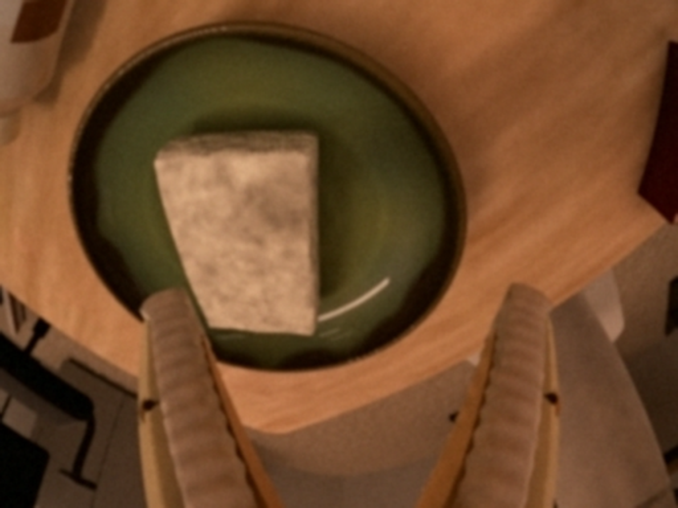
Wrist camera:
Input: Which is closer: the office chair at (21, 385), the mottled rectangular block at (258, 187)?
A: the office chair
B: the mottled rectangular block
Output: B
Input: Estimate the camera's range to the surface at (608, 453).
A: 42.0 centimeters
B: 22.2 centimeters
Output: B
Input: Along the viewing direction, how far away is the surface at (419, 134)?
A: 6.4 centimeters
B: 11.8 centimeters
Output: B
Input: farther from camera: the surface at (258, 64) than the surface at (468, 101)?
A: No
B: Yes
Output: A
